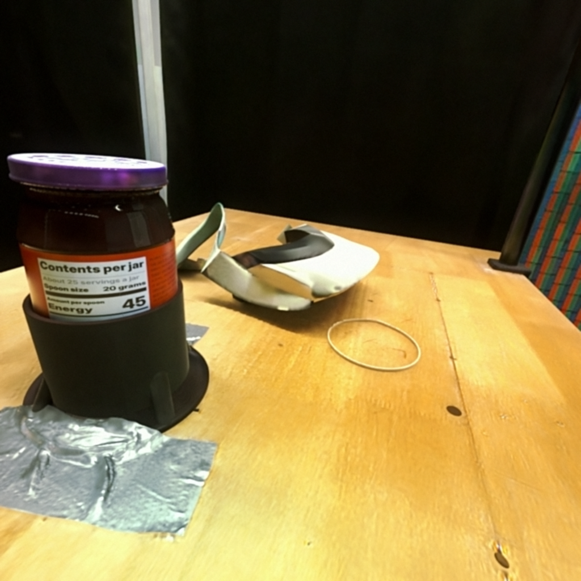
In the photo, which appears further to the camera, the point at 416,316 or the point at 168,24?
the point at 168,24

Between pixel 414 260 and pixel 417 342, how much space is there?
270 millimetres

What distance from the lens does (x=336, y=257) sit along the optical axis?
315mm

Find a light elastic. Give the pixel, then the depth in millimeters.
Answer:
[366,320], 325 millimeters

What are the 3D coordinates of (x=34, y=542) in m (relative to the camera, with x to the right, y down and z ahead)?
(-0.101, 0.099, 0.131)

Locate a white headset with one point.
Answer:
[276, 272]

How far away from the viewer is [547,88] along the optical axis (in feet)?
2.18

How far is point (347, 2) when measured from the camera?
2.098 feet

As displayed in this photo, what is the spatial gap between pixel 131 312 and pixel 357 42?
73.8 cm

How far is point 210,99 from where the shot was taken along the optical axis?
75.8cm

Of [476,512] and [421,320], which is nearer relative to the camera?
[476,512]

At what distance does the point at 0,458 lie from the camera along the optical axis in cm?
16.1

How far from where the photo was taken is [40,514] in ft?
0.46

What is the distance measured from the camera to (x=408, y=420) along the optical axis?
0.21 m

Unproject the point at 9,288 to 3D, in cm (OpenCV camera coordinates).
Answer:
(-27.0, -0.2, 32.0)

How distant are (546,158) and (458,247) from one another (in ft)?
0.69

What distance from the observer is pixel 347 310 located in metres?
0.35

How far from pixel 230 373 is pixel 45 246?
0.14 m

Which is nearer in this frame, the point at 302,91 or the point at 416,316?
the point at 416,316
